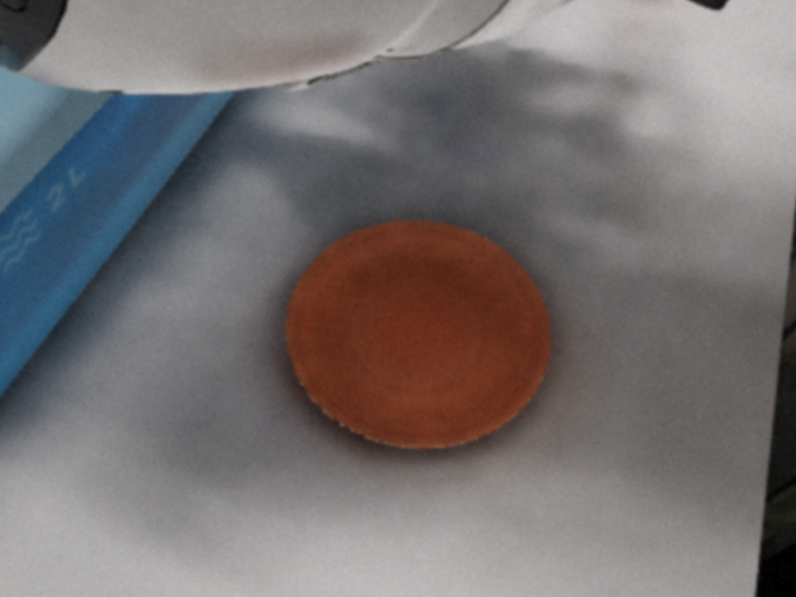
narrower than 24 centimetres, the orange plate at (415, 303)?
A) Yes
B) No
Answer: A
